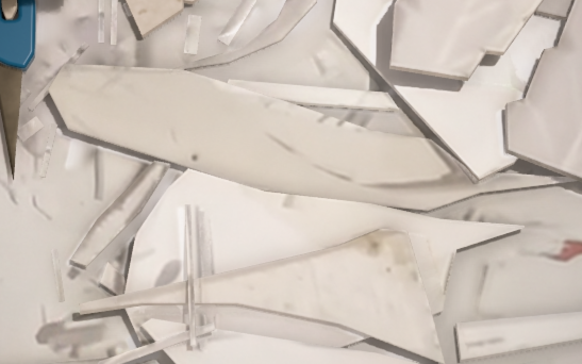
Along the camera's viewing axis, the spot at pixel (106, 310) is 1.39 meters out.
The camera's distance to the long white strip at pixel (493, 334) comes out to 1.40 meters.
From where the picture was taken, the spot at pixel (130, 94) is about 1.41 meters away.
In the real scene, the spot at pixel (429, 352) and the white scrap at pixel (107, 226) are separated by 0.18 meters, point to point.
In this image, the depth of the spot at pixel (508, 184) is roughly 1.41 meters.
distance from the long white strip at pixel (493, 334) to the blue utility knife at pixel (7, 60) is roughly 0.30 meters
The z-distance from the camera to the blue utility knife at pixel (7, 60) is 1.41 meters.
